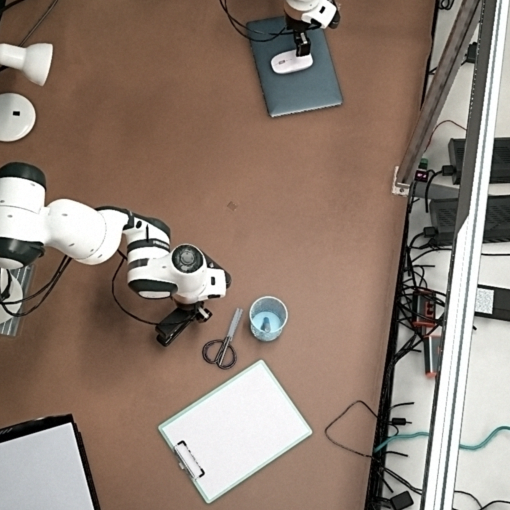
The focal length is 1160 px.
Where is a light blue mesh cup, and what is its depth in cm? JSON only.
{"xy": [254, 326], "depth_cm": 284.7}
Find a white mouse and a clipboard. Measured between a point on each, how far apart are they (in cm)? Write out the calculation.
White mouse: at (277, 62), depth: about 319.7 cm
Clipboard: at (271, 425), depth: about 285.4 cm
Gap in the image plane: about 94.8 cm
Depth gap = 319.7 - 285.4 = 34.3 cm
Total distance = sqrt(gap in the image plane^2 + depth gap^2) = sqrt(94.8^2 + 34.3^2) = 100.8 cm
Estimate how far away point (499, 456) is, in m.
2.871
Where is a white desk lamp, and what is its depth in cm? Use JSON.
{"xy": [10, 123], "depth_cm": 309.9}
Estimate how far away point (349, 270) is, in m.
3.022
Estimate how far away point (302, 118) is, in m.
3.177
